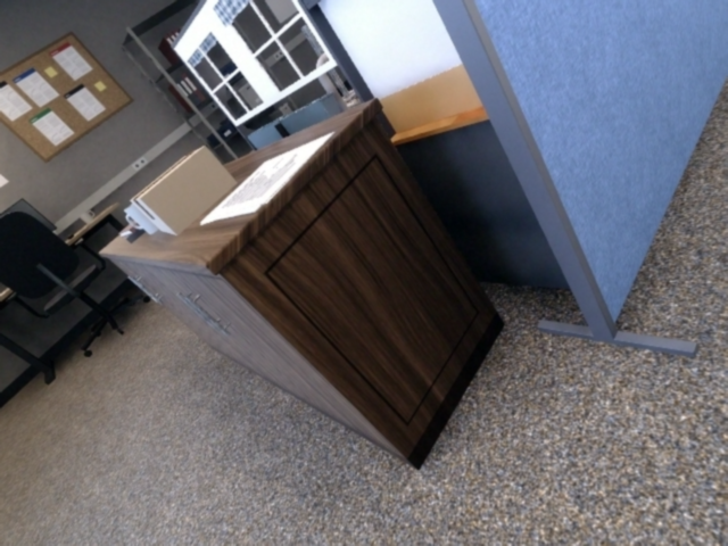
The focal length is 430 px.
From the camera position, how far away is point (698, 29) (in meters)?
1.149

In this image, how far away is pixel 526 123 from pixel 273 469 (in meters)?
1.127

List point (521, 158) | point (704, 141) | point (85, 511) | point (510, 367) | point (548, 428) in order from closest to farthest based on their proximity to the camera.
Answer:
point (521, 158) → point (548, 428) → point (510, 367) → point (704, 141) → point (85, 511)

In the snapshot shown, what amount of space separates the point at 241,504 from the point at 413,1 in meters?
1.327

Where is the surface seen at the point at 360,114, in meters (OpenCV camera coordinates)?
(-0.008, -0.301, 0.810)

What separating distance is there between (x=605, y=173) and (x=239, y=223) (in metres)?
0.723

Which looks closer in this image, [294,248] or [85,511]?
[294,248]

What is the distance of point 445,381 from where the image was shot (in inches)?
39.95

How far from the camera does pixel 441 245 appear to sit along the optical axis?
984 mm

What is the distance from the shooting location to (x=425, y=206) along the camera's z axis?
0.947 meters

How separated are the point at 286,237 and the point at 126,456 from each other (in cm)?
163.7

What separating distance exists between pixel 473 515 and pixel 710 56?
138.8 cm

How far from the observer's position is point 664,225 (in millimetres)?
1085

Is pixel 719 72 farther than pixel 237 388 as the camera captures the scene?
No

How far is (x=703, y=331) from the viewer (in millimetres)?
842

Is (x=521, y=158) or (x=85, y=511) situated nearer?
(x=521, y=158)

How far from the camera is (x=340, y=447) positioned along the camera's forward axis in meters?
1.167

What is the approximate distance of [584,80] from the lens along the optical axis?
0.794 metres

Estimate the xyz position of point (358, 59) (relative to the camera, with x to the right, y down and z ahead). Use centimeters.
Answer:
(-1.2, -50.1, 100.3)

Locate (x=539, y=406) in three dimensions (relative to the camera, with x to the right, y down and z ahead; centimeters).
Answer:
(38.0, 28.9, 92.3)

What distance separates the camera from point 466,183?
3.418 feet

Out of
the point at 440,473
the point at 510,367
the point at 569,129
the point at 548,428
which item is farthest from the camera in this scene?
the point at 510,367

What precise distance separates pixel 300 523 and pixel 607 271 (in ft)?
3.045
